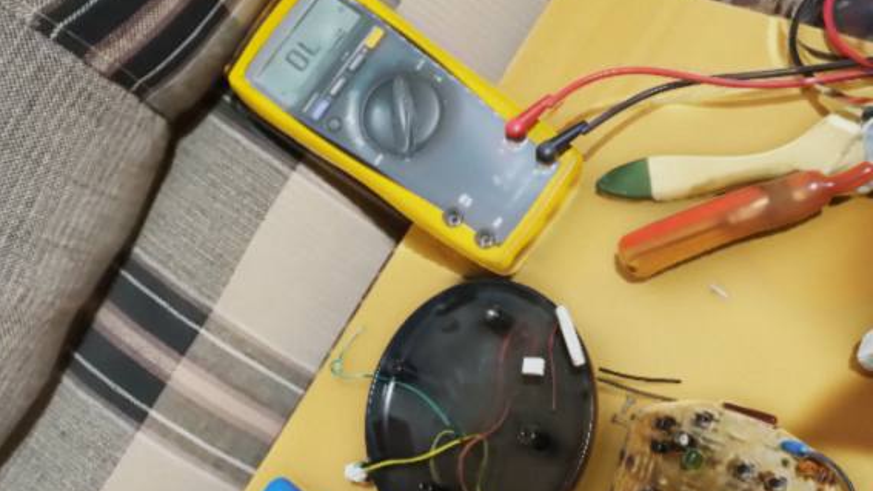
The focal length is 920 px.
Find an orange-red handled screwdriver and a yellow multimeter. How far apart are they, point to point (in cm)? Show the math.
Orange-red handled screwdriver: at (692, 228), depth ≈ 38.4 cm
Yellow multimeter: at (385, 123), depth ≈ 45.3 cm
Gap across the image ≈ 13.5 cm
Depth gap = 45.3 − 38.4 = 6.9 cm
Total distance = √(gap across the image² + depth gap²) = √(13.5² + 6.9²) = 15.2 cm
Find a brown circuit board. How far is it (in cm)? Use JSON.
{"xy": [718, 487], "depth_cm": 34.7}
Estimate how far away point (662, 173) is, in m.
0.42
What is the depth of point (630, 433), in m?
0.38
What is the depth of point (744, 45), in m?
0.43
